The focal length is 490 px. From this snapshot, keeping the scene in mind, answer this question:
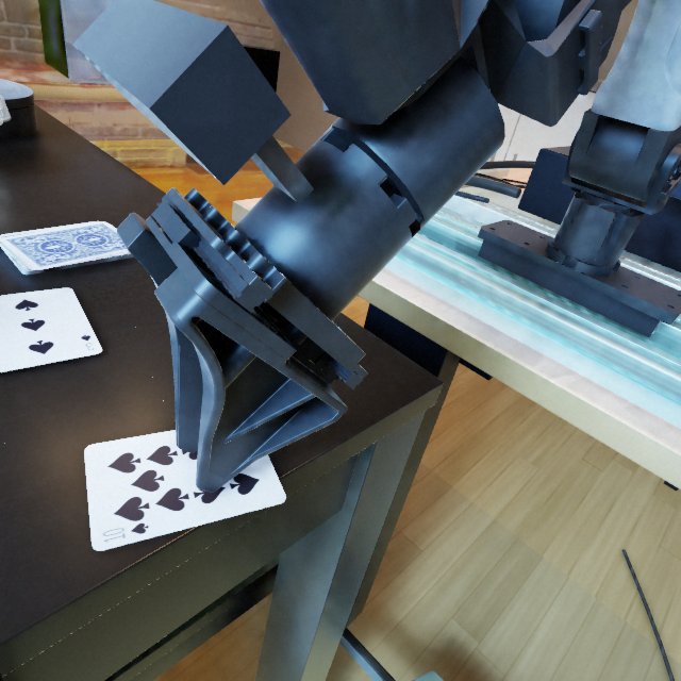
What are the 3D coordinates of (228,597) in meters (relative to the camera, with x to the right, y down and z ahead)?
(-0.114, 0.260, 0.500)

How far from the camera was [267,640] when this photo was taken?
0.560 m

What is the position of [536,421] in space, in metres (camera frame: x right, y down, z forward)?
(0.618, 0.256, 1.555)

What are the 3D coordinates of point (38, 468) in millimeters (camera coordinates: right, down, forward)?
(-145, 62, 238)

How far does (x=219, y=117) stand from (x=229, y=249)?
50 millimetres

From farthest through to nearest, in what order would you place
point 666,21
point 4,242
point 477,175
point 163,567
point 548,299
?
point 477,175 → point 548,299 → point 4,242 → point 666,21 → point 163,567

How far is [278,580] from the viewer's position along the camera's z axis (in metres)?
0.499

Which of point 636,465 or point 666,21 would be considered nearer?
point 666,21

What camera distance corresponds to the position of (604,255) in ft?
1.495

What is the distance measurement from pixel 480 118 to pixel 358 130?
0.046 m

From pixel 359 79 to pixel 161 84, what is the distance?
0.064 meters

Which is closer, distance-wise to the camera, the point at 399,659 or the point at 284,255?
the point at 284,255

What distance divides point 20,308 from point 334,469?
0.239 meters

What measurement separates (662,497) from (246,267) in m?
1.600

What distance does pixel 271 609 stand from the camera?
1.735ft

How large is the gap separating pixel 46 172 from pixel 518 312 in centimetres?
53.2

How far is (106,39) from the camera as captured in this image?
0.148 meters

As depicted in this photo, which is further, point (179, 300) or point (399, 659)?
point (399, 659)

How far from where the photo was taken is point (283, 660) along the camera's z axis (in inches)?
21.47

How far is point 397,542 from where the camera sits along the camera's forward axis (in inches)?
43.37

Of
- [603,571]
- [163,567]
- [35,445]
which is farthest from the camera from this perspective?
[603,571]

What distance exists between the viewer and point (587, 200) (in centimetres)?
45.1

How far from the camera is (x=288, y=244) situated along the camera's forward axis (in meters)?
0.183
